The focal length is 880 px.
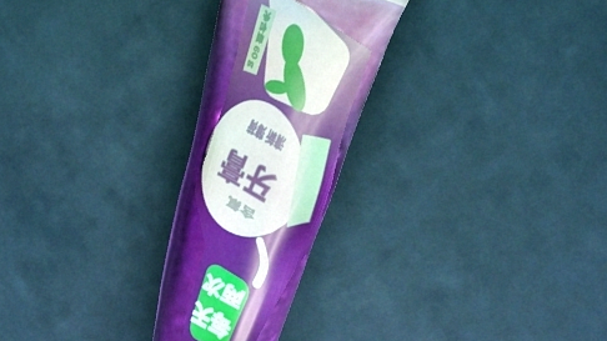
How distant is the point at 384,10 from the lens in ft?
0.77

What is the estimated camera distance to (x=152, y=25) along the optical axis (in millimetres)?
254

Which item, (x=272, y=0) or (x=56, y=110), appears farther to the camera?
(x=56, y=110)

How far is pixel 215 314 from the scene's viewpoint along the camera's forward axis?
0.25m

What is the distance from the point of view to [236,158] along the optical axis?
243mm

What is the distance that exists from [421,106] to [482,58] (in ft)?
0.07

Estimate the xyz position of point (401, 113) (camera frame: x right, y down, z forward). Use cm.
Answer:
(2.9, -1.7, 25.6)

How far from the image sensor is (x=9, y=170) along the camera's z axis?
275 millimetres

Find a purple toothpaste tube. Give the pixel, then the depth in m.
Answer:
(330, 44), 0.237 m

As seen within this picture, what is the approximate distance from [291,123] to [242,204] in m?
0.03

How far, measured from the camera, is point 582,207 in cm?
26.2

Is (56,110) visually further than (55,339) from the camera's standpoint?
No

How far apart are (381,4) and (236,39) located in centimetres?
4.0

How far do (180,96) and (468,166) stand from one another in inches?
3.46

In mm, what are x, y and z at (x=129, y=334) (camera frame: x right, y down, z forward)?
(-58, 55, 293)

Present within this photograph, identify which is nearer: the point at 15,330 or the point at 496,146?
the point at 496,146

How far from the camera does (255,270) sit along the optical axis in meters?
0.25

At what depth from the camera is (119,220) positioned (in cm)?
27.8
